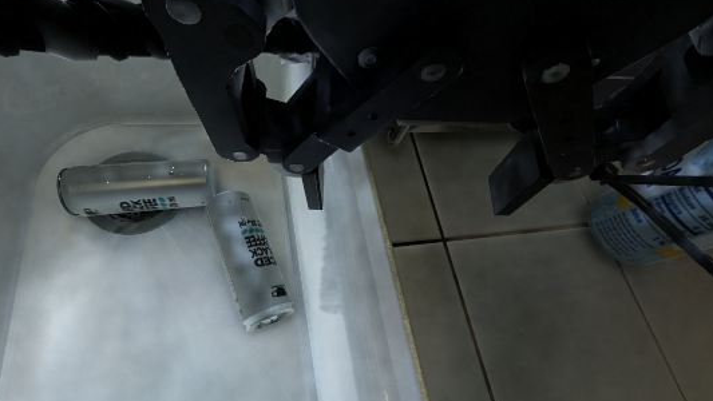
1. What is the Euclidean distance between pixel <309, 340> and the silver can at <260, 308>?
around 7.6 centimetres
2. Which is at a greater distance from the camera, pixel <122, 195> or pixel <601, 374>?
pixel <122, 195>
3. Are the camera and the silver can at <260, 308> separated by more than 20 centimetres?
yes
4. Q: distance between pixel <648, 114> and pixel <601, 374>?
around 20.8 centimetres
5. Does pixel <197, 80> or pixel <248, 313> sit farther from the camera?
pixel <248, 313>
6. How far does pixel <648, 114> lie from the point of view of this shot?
around 11.7 centimetres
